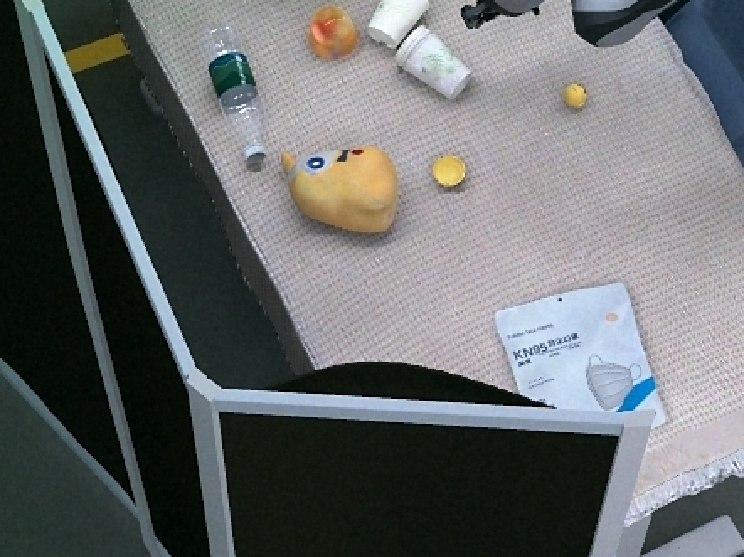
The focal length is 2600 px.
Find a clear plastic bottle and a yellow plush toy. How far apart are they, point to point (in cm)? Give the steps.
Clear plastic bottle: pixel (219, 54), depth ≈ 384.1 cm
Yellow plush toy: pixel (315, 187), depth ≈ 372.8 cm
Offset across the image ≈ 25.3 cm
Depth offset = 384.1 - 372.8 = 11.3 cm
Total distance = sqrt(offset across the image^2 + depth offset^2) = sqrt(25.3^2 + 11.3^2) = 27.7 cm
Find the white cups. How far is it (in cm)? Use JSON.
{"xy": [441, 63], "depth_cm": 386.1}
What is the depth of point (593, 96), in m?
3.924
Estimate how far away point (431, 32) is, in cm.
388.6
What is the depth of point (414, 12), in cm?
391.1
